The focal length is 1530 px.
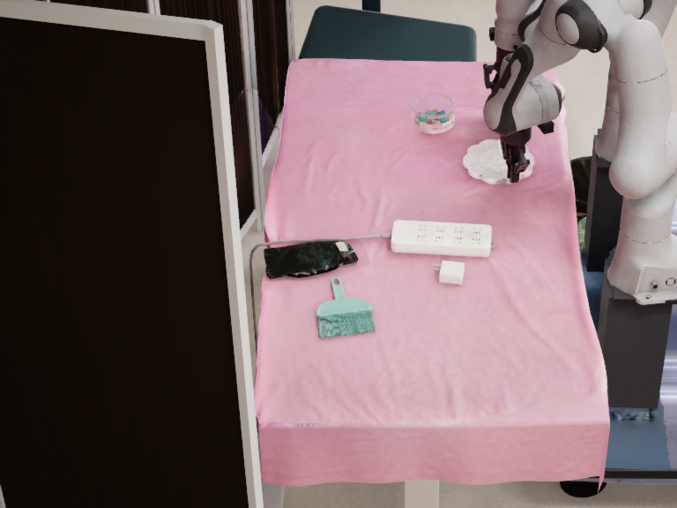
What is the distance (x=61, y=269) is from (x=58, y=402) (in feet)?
1.15

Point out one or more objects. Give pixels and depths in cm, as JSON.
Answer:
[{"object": "white plug", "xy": [447, 271], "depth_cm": 341.7}, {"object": "white power strip", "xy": [466, 236], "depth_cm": 351.1}, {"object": "black package", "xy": [267, 261], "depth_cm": 349.9}, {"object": "clear round tub", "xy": [436, 127], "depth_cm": 388.4}, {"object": "small green broom brush", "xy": [345, 310], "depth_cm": 334.3}, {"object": "power strip cable", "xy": [303, 240], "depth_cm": 355.2}]

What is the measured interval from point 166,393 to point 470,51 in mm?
2176

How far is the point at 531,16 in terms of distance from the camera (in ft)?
11.75

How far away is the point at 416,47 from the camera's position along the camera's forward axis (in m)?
4.75

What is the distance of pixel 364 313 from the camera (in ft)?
10.96

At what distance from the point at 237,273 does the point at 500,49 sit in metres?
1.38

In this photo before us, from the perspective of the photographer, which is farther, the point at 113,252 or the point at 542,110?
the point at 542,110

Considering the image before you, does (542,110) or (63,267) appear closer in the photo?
(63,267)

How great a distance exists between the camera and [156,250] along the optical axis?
2.65 metres

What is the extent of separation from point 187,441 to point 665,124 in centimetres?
115.9

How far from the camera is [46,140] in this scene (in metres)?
2.57

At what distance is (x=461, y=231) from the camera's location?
11.575 ft

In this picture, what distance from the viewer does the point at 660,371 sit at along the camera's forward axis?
350.2cm

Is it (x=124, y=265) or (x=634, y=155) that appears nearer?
(x=124, y=265)

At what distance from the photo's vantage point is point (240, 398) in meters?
2.82

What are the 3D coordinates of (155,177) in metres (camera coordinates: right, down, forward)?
(-0.306, -0.127, 2.553)

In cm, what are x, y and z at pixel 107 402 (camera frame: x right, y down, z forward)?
(-44.3, 28.5, 293.4)
